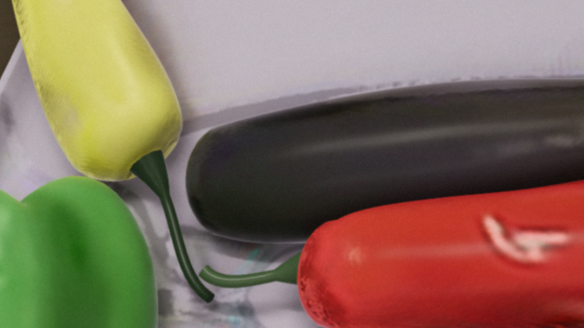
- Of the red chili pepper seen at (x=502, y=270) and the yellow long pepper seen at (x=81, y=17), is the latter farther from the camera?
- Yep.
- Distance of the red chili pepper seen at (x=502, y=270) relative to the yellow long pepper seen at (x=81, y=17)?
- ~14.5 cm.
- Which object has the greater depth, the surface at (x=200, y=126) or the surface at (x=107, y=282)?
- The surface at (x=200, y=126).
- Can you tell how far the surface at (x=304, y=84) is from the camera?
- ~29.7 cm.
- Give me the depth of the surface at (x=549, y=109).
- ~24.3 cm.
- Can you tell if the surface at (x=152, y=73) is more than 70 cm away from the camera?
- Nope.
- I'd like the distance from the camera to the surface at (x=466, y=288).
- ~23.0 cm.
- What depth would a depth sensor at the camera report for the surface at (x=410, y=246)?
- ~23.4 cm.
